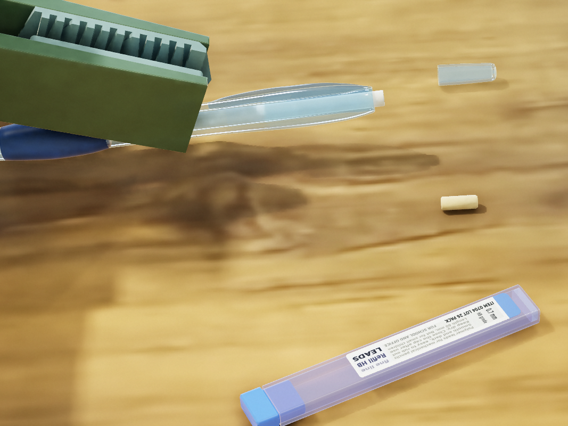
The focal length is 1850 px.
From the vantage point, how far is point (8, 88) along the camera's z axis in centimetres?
47.4

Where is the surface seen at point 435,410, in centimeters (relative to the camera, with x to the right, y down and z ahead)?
(3.6, 4.7, 43.7)

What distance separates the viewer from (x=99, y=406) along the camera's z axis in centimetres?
44.5

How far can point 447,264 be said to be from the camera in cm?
47.3

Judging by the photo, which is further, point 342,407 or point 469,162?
point 469,162

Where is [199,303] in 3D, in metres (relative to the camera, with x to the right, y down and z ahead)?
(-0.021, 0.023, 0.468)

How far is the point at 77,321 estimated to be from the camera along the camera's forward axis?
46.6 cm

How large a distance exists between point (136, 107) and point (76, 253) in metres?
0.04

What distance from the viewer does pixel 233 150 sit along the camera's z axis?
51.0 cm

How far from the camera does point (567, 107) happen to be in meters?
0.52

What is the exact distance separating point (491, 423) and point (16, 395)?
115mm

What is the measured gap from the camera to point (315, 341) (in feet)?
1.50

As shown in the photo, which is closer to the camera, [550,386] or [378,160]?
[550,386]

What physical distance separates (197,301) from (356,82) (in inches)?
3.74

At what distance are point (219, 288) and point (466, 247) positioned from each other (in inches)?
2.54

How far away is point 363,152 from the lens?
0.51m

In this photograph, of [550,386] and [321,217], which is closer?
[550,386]
